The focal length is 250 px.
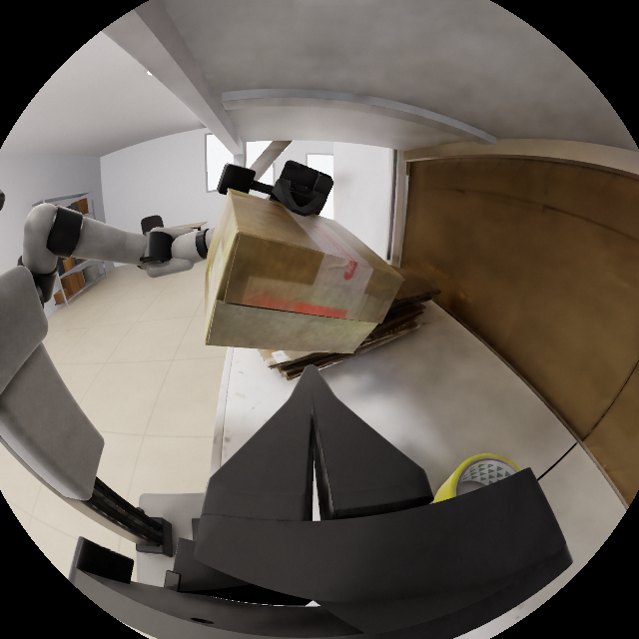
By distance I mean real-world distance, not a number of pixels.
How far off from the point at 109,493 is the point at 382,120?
108.8 centimetres

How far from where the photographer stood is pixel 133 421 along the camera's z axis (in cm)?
126.4

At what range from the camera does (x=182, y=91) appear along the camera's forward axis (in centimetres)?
13.6

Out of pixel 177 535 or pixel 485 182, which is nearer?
pixel 485 182

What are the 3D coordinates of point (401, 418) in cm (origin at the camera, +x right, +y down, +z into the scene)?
(10.7, 12.9, 29.5)

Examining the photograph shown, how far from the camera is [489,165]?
353mm

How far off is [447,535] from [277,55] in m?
0.310

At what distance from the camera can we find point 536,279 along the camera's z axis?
0.310 metres

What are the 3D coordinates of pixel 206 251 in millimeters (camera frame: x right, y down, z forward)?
(-228, -137, 454)

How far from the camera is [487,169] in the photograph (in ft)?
1.186

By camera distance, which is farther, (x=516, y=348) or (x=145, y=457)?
(x=145, y=457)

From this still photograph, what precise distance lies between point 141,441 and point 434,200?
1.876m

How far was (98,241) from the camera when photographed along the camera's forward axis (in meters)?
0.311

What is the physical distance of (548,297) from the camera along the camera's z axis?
28.8cm

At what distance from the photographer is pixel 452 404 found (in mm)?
308

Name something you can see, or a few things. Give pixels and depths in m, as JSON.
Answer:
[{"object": "brown cardboard box", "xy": [313, 279], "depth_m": 0.163}]

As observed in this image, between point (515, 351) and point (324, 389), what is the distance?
473 millimetres

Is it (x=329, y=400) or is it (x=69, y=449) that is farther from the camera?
(x=69, y=449)
